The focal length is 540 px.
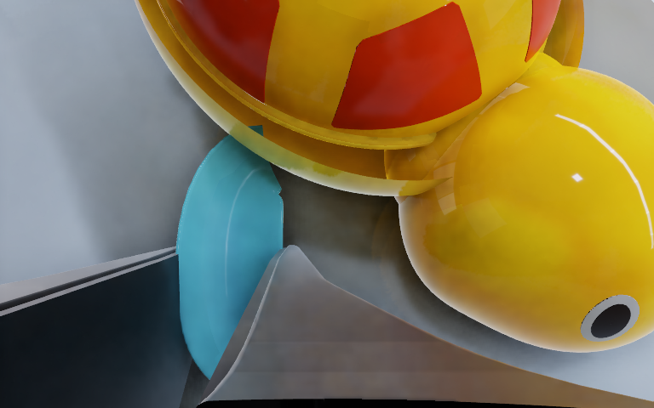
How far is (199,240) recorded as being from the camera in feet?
0.27

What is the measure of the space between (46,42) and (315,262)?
81 mm

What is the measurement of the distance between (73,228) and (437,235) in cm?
7.4

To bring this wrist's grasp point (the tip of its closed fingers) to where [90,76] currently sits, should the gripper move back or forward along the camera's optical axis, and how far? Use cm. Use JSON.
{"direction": "forward", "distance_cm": 2.8}

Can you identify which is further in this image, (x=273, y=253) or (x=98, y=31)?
(x=98, y=31)

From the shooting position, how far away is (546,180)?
67 mm

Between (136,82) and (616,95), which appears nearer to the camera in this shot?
(616,95)

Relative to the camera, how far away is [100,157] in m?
0.11

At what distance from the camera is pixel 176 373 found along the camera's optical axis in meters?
0.08

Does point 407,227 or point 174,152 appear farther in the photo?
point 174,152

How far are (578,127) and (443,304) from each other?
47 mm

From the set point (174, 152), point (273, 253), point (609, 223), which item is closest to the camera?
point (609, 223)

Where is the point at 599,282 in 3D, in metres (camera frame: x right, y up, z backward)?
(0.034, -0.010, -0.067)

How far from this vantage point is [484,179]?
71 millimetres

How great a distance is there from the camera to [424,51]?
65 mm

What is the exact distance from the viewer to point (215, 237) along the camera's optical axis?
0.274 ft

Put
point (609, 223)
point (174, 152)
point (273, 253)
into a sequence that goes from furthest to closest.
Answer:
point (174, 152) → point (273, 253) → point (609, 223)

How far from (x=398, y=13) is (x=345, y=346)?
45mm

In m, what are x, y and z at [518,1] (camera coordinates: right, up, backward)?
(0.024, 0.025, -0.066)

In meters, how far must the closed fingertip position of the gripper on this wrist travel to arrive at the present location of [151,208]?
0.03

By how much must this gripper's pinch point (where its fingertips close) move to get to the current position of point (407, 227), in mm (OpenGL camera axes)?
(28, 7, 8)

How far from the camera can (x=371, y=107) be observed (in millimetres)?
70

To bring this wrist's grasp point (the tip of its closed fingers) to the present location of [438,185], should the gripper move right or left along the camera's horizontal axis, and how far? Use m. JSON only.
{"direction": "right", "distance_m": 0.031}

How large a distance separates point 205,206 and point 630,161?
5.8cm

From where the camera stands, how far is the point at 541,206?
6.7cm

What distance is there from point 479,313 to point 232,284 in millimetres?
38

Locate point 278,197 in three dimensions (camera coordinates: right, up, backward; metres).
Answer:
(-0.008, 0.001, -0.086)
